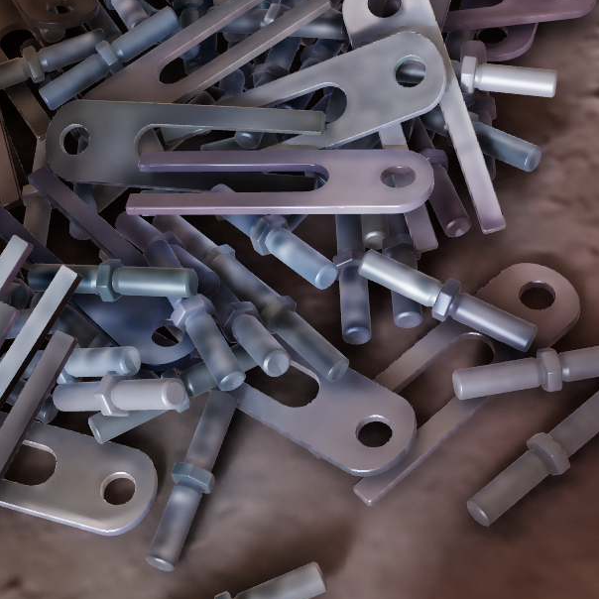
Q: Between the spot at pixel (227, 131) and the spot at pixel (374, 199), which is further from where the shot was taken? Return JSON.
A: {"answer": "spot at pixel (227, 131)"}
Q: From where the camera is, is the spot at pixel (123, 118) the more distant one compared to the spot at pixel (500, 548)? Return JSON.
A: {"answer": true}
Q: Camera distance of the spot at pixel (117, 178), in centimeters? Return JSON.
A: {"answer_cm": 42.6}
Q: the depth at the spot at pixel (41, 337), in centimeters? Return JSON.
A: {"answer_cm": 38.8}
